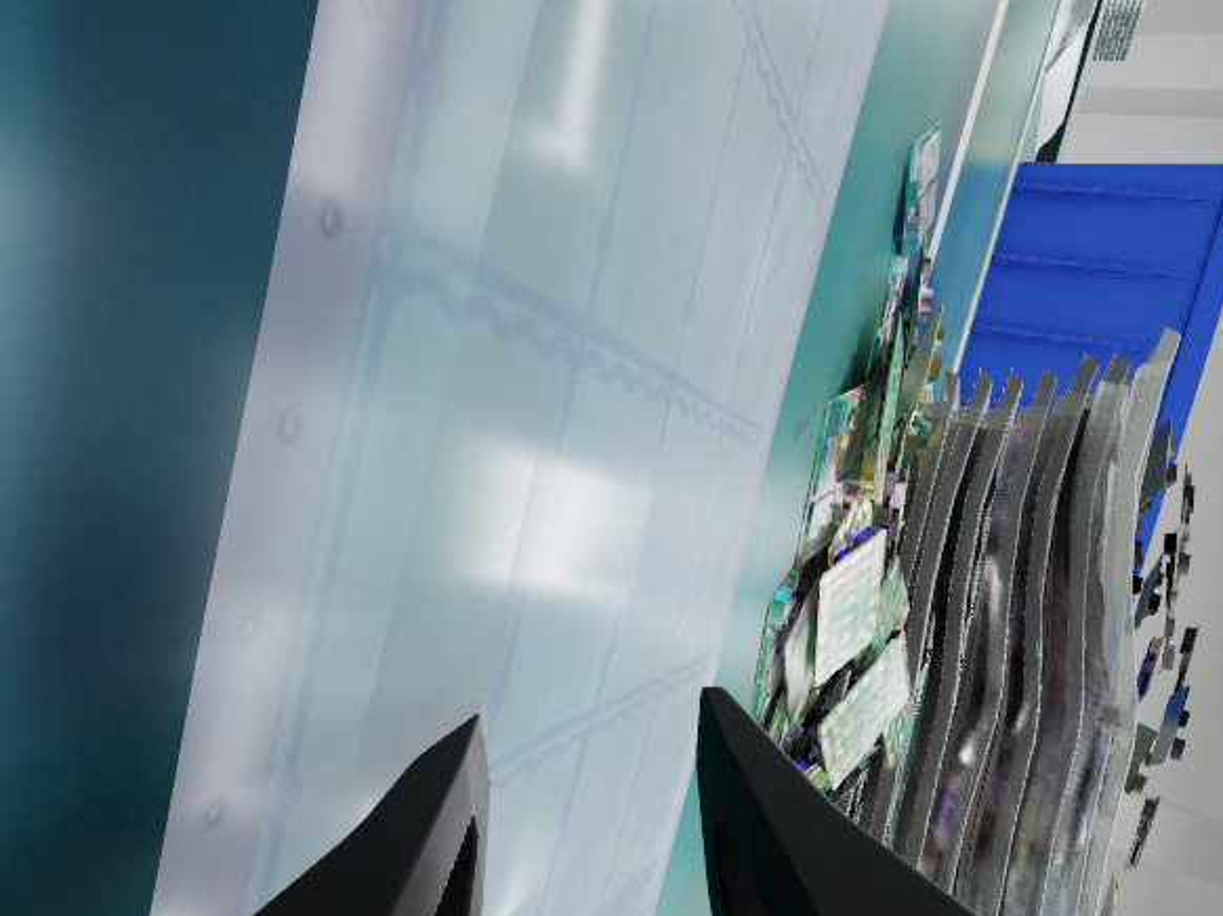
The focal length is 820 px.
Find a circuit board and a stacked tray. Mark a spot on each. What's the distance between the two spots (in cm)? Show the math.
Circuit board: at (847, 406), depth ≈ 29.3 cm
Stacked tray: at (1112, 669), depth ≈ 42.2 cm
Difference in the image plane ≈ 21.5 cm
Depth difference = 42.2 − 29.3 = 12.9 cm
Straight-line distance = √(difference in the image plane² + depth difference²) = √(21.5² + 12.9²) = 25.1 cm
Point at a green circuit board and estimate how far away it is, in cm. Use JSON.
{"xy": [852, 734], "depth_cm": 36.5}
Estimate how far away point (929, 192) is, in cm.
34.0
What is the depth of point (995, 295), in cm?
91.5
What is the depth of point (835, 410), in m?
0.292
